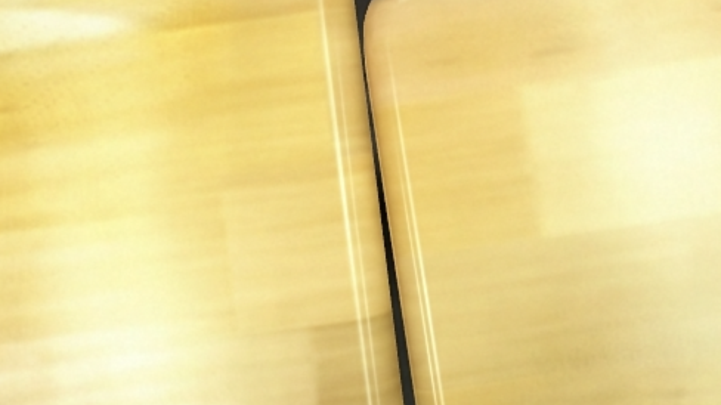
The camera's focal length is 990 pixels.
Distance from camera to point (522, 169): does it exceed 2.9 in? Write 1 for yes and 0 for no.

1

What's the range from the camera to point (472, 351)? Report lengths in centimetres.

About 17.0 cm from the camera.

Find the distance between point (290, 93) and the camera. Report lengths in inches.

Point (290, 93) sits about 6.7 in away.

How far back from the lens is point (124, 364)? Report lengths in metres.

0.171 m, roughly.

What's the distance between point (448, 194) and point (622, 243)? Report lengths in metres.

My estimate is 0.031 m.

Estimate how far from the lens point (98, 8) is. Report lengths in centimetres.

Close to 17.2 cm.

